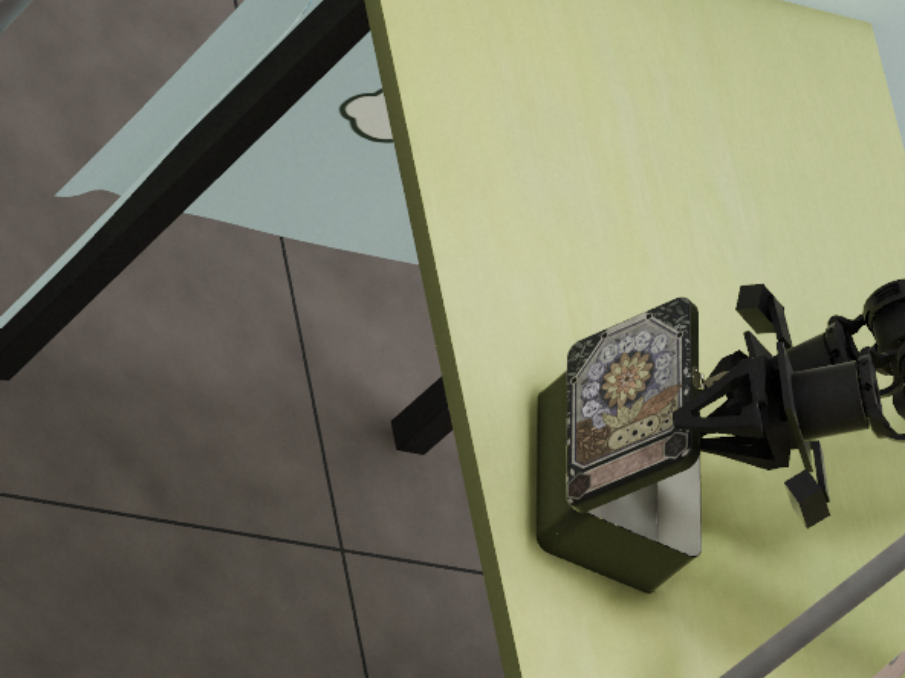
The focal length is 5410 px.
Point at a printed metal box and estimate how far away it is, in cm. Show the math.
Position in the image: (618, 506)
Edge pixels: (605, 575), (642, 313)
Size in the image = √((642 - 605)² + (575 - 313)²) = 265 px
Actual size ≈ 22.2 cm
Distance = focal length × actual size / size in the image = 5410 × 22.2 / 265 = 453.2 cm
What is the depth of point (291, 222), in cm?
527.2
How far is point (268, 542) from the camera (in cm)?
538.4
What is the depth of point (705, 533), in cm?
465.5
